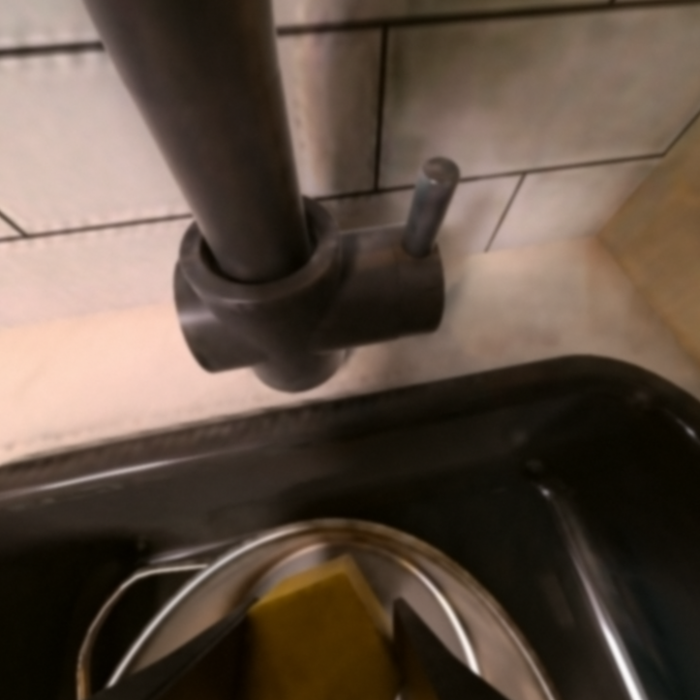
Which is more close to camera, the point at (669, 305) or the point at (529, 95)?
The point at (529, 95).
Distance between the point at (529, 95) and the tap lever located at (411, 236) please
~0.052 meters.
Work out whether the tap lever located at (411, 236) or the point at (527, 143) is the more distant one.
The point at (527, 143).
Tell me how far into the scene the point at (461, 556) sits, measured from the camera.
~0.133 meters.
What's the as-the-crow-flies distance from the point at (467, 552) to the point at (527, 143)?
~0.153 meters.
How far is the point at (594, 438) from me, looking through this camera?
~0.114 meters.
